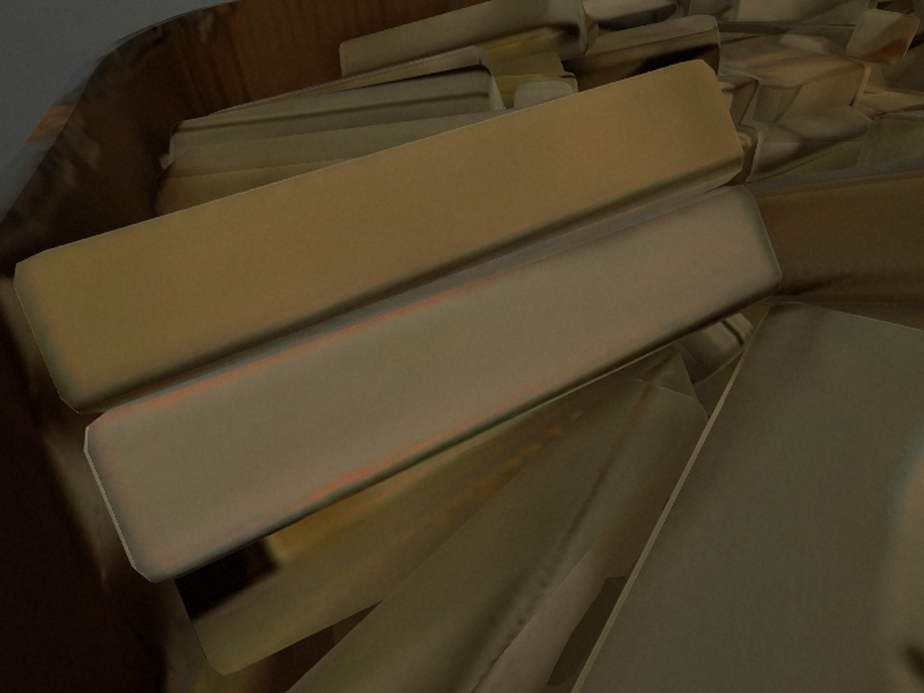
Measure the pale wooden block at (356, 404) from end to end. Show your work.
Actual size ≈ 10.6 cm
Edges: (108, 508), (768, 234)
Apparent size = √((768 − 108)² + (508 − 234)²) = 715 px
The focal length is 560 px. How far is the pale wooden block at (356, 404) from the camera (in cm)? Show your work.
Distance from the camera = focal length × actual size / apparent size = 560 × 10.6 / 715 = 8.3 cm
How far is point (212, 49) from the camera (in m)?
0.229
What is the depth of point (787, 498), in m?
0.061
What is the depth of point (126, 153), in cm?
15.2
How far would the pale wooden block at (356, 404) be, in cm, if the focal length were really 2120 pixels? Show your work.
Distance from the camera = focal length × actual size / apparent size = 2120 × 10.6 / 715 = 31.4 cm
